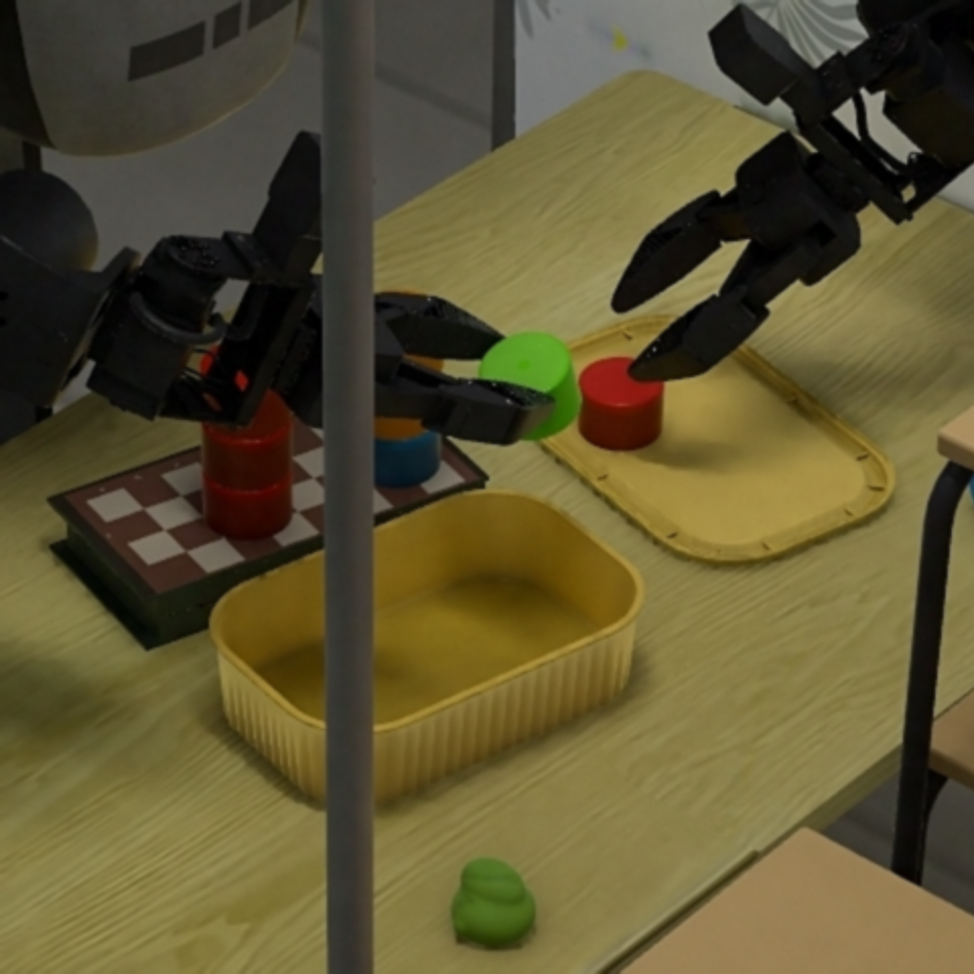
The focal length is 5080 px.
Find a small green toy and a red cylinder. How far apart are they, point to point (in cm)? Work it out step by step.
Small green toy: pixel (490, 891), depth ≈ 280.0 cm
Red cylinder: pixel (250, 475), depth ≈ 300.9 cm
Gap in the image plane ≈ 27.4 cm
Depth gap = 300.9 - 280.0 = 20.9 cm
Total distance = √(gap in the image plane² + depth gap²) = √(27.4² + 20.9²) = 34.5 cm
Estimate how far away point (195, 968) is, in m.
2.79
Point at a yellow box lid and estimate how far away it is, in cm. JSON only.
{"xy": [747, 445], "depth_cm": 319.2}
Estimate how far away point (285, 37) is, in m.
2.97
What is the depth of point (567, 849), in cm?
287.9
